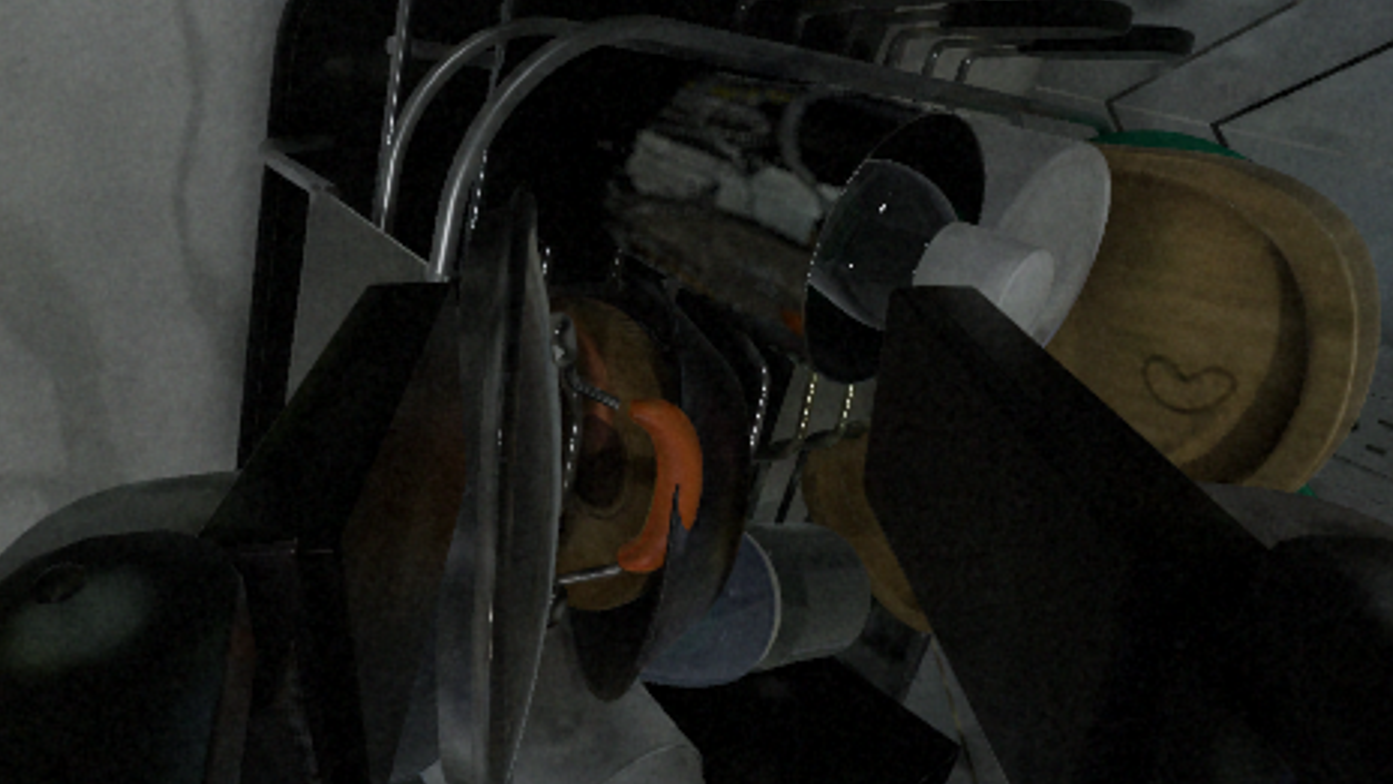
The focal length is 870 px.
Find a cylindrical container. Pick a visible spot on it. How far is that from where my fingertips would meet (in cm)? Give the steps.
Where the fingertips would meet: at (661, 398), depth ≈ 8.1 cm
Cylindrical container: at (830, 572), depth ≈ 38.1 cm
Ahead = object depth - fingertip depth = 38.1 - 8.1 = 30.0 cm
Right of the fingertips ≈ 10.0 cm
Down from the fingertips ≈ 10.8 cm
Distance = √(ahead² + right² + down²) = √(30.0² + 10.0² + 10.8²) = 33.4 cm
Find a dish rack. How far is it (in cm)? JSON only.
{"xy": [379, 10], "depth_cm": 26.6}
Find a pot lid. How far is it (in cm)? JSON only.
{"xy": [502, 617], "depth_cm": 14.8}
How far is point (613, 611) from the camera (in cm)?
29.9
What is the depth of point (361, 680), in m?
0.048
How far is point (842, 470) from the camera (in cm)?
43.6
